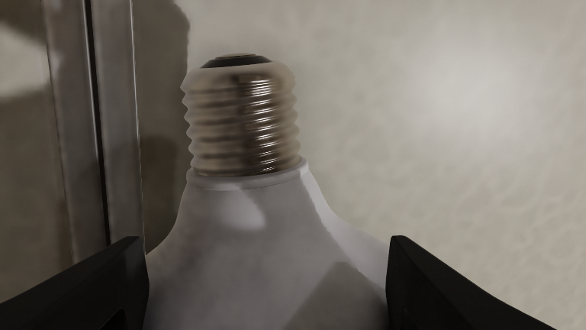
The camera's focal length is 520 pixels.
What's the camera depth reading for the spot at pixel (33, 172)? Roughly 145mm.
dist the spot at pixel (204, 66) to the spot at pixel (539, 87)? I get 125mm.
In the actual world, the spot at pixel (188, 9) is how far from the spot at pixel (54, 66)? I get 38mm.
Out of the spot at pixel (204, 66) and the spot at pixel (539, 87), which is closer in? the spot at pixel (204, 66)
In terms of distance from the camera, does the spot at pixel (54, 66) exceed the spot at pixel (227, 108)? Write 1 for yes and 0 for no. 1
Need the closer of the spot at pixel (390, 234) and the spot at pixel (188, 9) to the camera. The spot at pixel (188, 9) is the nearer one.
